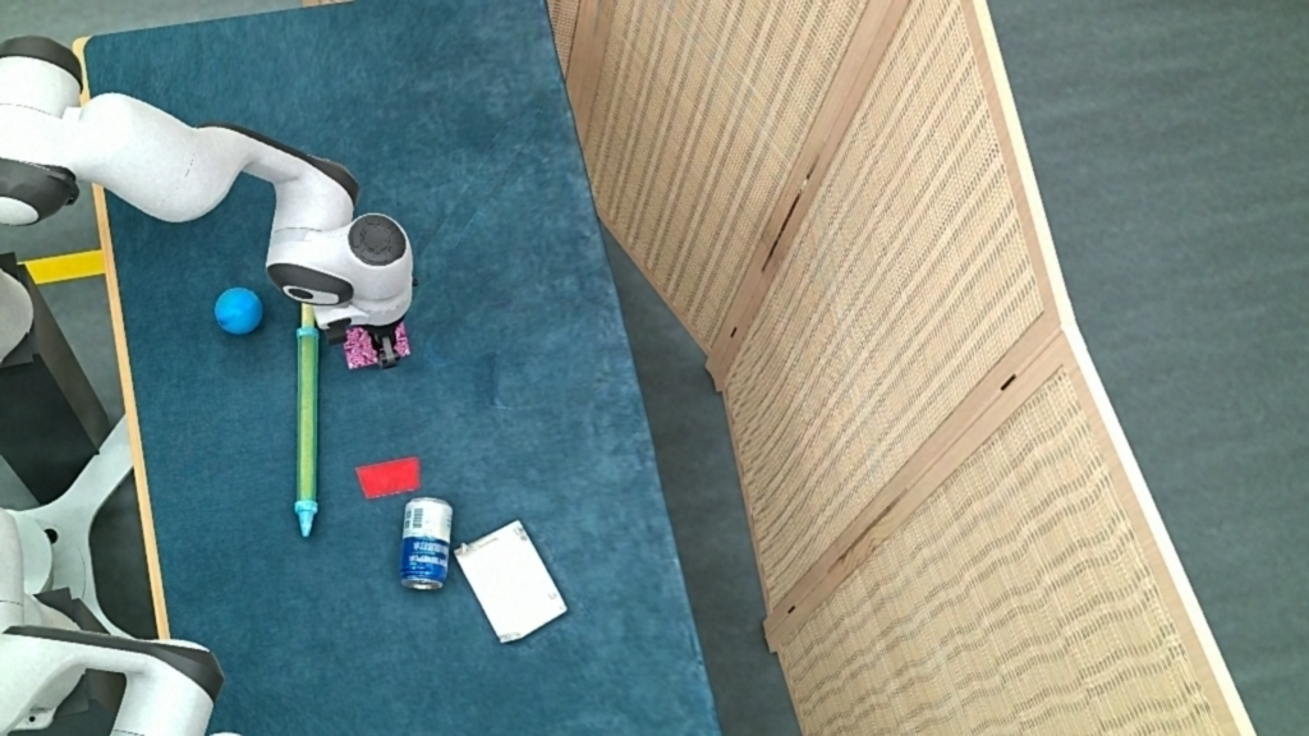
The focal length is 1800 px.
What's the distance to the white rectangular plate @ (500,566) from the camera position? That's 2.52 m.
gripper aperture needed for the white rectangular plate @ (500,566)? Something like 0.10 m.
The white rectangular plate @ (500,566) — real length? My estimate is 0.15 m.
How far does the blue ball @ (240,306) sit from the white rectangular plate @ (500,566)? Somewhere around 0.52 m.
